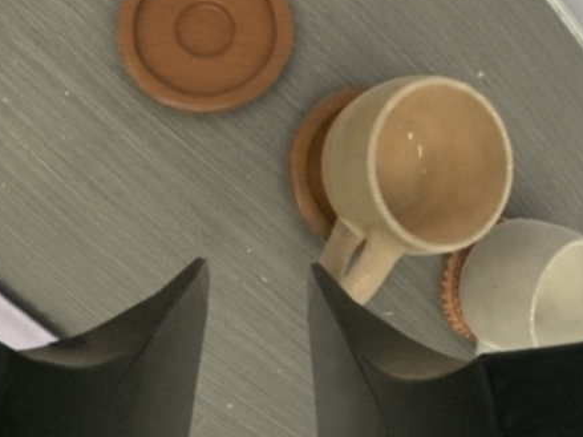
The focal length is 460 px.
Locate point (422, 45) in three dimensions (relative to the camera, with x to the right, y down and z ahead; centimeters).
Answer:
(9.6, -12.3, 31.0)

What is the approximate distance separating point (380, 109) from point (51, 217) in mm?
204

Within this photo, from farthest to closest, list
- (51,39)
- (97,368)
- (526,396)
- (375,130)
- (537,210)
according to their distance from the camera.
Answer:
1. (537,210)
2. (51,39)
3. (375,130)
4. (97,368)
5. (526,396)

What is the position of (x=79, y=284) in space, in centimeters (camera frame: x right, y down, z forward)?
(-13.3, 4.3, 26.9)

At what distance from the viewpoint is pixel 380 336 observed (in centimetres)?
8.5

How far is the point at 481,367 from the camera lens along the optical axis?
0.109ft

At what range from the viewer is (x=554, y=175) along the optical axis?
347mm

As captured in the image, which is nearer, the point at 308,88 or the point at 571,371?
the point at 571,371

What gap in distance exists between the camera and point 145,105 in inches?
10.65

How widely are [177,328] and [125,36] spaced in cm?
21.4

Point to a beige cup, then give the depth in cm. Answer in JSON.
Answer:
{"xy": [416, 129], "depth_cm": 29.3}

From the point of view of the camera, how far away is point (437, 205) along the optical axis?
0.289 m

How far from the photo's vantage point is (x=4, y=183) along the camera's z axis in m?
0.253

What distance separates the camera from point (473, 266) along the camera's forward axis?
0.289 meters

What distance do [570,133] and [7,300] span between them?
44.8 centimetres

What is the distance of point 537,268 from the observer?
0.241 m

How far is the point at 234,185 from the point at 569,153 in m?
0.285
